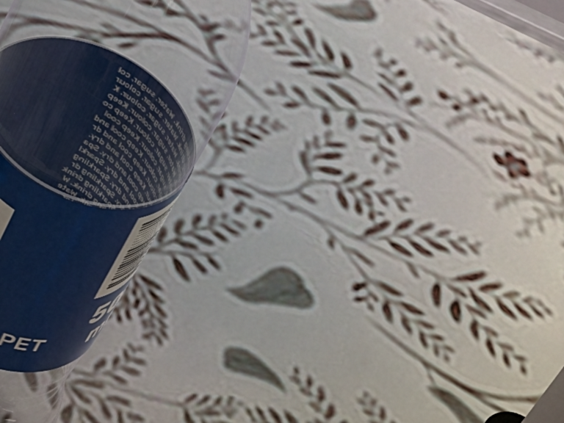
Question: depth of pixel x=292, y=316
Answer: 31in

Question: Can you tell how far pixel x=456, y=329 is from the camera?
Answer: 32in

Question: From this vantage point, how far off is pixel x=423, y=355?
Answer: 31in

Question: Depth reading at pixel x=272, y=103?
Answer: 33in

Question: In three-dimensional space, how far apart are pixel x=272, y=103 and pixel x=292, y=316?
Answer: 4in

